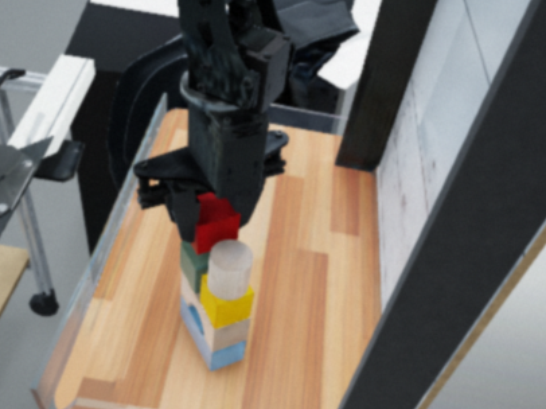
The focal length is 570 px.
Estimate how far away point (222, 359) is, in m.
0.440
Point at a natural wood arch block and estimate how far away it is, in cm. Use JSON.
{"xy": [211, 337], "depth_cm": 41.3}
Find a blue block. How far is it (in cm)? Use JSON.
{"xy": [191, 312], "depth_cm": 44.7}
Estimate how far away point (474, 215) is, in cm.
23.0
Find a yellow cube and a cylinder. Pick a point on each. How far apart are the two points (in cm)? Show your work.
Yellow cube: at (222, 308), depth: about 38.7 cm
Cylinder: at (237, 271), depth: about 36.3 cm
Offset across the image: about 2.8 cm
Depth offset = 38.7 - 36.3 = 2.4 cm
Distance = sqrt(offset across the image^2 + depth offset^2) = sqrt(2.8^2 + 2.4^2) = 3.7 cm
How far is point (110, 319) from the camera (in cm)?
47.0
